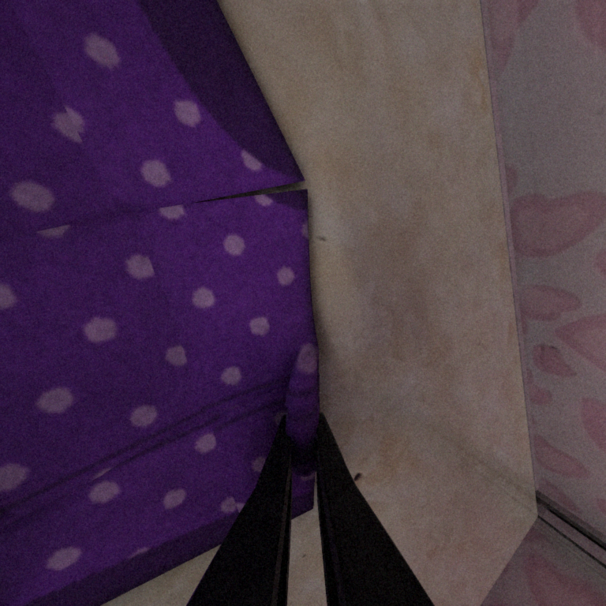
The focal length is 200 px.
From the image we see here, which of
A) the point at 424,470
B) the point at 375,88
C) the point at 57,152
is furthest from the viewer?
the point at 424,470

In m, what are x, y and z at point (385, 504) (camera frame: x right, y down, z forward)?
(0.061, 0.148, 0.144)

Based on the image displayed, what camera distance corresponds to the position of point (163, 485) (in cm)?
8.2

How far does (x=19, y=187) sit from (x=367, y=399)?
0.172m

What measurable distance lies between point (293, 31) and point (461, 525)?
0.384 metres

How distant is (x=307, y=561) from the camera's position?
12.2 centimetres

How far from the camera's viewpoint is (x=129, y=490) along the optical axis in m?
0.077

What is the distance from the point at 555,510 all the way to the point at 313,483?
43.5 cm

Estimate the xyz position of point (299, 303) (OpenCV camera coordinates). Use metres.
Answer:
(-0.002, 0.000, 0.094)

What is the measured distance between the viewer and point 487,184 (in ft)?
0.495

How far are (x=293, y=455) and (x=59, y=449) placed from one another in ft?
0.259

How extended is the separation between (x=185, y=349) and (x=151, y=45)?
10.7cm

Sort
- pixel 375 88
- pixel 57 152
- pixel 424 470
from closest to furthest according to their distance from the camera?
pixel 57 152
pixel 375 88
pixel 424 470

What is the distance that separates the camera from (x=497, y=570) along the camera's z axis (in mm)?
232

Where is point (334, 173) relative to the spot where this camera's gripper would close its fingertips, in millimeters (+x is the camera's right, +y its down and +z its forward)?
(17, -123, 11)

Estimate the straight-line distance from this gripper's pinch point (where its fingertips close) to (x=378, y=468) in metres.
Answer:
0.092

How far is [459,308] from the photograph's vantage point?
15.4cm

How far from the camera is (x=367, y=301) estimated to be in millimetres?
119

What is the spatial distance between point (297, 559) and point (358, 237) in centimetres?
19.6

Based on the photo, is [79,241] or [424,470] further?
[424,470]

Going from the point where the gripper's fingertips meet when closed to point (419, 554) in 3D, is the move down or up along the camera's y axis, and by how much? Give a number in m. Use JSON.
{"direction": "down", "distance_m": 0.159}

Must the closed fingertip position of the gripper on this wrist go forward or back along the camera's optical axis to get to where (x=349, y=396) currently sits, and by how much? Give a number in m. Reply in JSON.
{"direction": "forward", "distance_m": 0.030}

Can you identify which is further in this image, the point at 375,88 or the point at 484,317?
the point at 484,317

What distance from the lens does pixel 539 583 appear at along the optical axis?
25.1cm

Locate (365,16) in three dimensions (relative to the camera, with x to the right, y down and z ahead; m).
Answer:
(0.032, -0.146, 0.100)

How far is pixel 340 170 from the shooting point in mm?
103

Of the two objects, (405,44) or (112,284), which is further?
(405,44)
